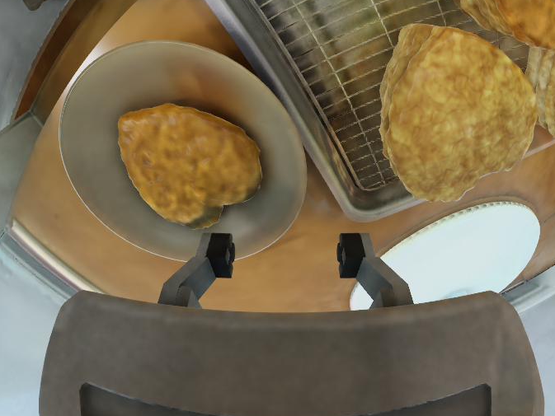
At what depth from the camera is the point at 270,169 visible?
21.0 centimetres

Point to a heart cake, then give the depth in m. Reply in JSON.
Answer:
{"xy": [482, 126], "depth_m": 0.130}

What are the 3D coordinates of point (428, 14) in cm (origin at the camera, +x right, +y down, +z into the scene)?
(11.8, -15.3, 14.2)

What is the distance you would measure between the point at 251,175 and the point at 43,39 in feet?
1.949

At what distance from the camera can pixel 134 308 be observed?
0.281 ft

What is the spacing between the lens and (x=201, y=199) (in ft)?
0.732

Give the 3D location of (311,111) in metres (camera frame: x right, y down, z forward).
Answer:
(0.027, -0.078, 0.202)

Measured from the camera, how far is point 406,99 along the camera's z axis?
5.04 inches

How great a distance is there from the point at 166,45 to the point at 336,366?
0.586ft

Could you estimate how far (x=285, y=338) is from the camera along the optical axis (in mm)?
78

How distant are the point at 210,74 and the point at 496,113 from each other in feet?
0.626

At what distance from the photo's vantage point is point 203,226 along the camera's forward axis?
250 millimetres

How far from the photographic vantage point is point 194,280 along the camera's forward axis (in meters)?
0.111

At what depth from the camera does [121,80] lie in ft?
0.496

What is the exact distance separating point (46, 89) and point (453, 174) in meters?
0.847

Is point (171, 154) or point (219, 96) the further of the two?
point (171, 154)

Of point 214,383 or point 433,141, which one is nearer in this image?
point 214,383

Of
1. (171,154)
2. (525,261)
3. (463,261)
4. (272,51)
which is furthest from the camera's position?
(525,261)
